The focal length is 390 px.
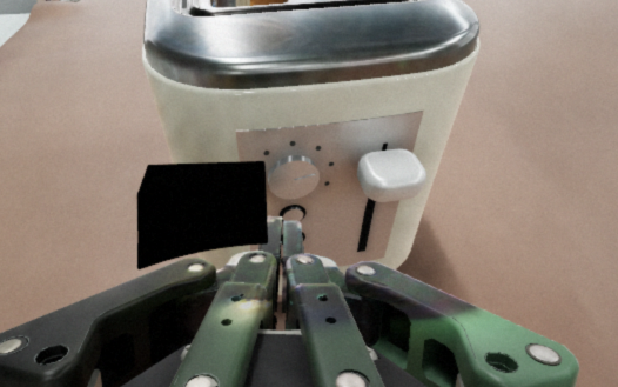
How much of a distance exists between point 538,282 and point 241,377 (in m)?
0.28

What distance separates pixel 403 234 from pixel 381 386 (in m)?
0.17

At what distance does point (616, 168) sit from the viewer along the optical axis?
1.252 feet

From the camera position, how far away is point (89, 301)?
0.309 ft

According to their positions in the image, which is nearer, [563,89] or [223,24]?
[223,24]

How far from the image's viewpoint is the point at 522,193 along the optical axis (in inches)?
13.92

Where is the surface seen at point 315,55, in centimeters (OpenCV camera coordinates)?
(0.2, -5.1, 14.3)

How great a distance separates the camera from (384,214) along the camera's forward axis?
8.28 inches

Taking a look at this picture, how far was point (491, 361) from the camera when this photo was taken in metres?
0.08

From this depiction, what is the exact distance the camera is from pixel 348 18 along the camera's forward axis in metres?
0.16

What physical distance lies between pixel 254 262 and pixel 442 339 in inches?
2.16

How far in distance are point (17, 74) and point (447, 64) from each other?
559mm

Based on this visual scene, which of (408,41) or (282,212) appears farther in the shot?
(282,212)

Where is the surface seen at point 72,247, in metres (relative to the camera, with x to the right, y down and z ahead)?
(-0.186, 0.042, 0.294)

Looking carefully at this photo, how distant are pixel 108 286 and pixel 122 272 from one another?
0.044 feet

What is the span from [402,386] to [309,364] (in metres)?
0.02

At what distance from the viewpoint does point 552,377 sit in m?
0.08

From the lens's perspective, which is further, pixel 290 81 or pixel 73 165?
pixel 73 165

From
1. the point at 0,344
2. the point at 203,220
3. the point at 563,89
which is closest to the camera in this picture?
the point at 203,220

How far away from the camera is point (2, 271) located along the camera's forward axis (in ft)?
0.91

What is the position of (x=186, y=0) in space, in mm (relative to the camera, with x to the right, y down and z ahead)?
(-59, -93, 182)

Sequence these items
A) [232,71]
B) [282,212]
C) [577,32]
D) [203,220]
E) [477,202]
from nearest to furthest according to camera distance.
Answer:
[203,220]
[232,71]
[282,212]
[477,202]
[577,32]

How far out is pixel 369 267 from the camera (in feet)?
0.39
